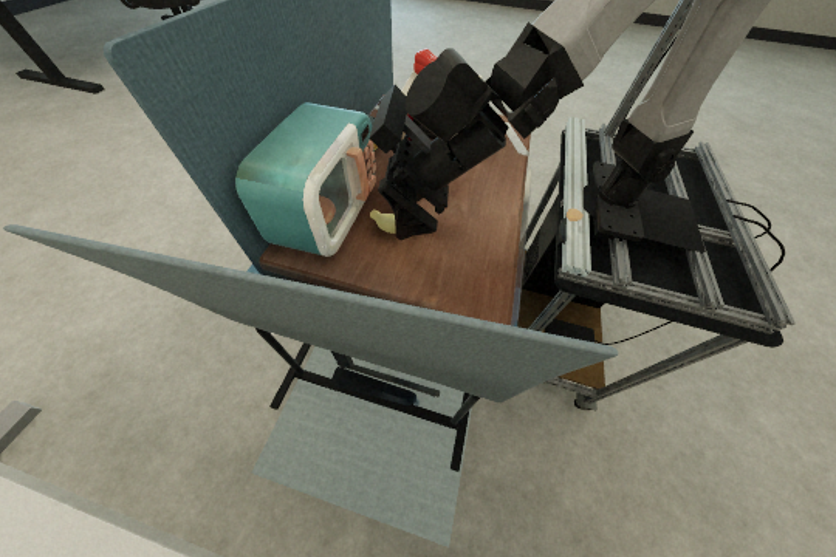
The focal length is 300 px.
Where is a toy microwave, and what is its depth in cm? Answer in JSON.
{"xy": [322, 152], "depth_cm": 38.4}
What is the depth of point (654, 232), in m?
0.525
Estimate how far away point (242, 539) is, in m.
0.758
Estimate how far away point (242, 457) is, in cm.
85.8
